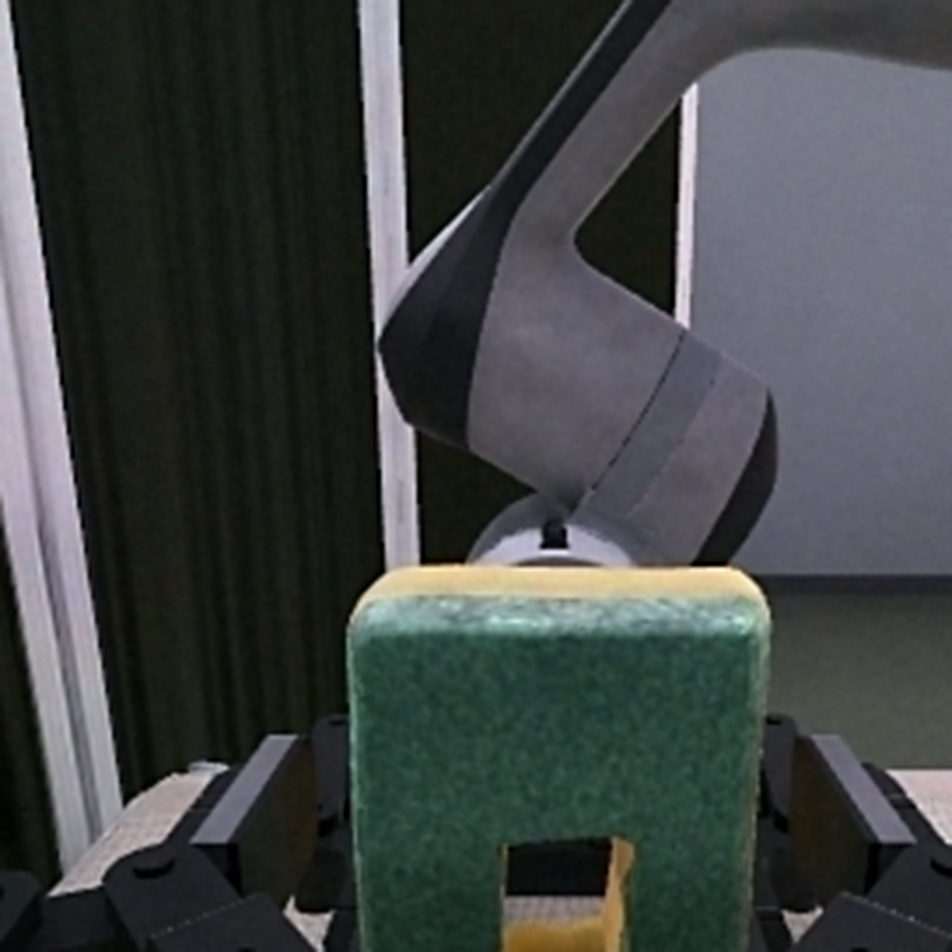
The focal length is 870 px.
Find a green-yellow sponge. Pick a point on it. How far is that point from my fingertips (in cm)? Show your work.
Where the fingertips would meet: at (553, 769), depth ≈ 16.2 cm
Green-yellow sponge: at (432, 666), depth ≈ 13.2 cm
Forward = object depth - fingertip depth = 13.2 - 16.2 = -3.0 cm
Right of the fingertips ≈ -1.8 cm
Down from the fingertips ≈ -2.2 cm
Straight-line distance = √(forward² + right² + down²) = √((-3.0)² + (-1.8)² + (-2.2)²) = 4.1 cm
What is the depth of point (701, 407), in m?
0.35
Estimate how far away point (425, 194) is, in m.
1.18
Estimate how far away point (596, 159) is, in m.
0.32
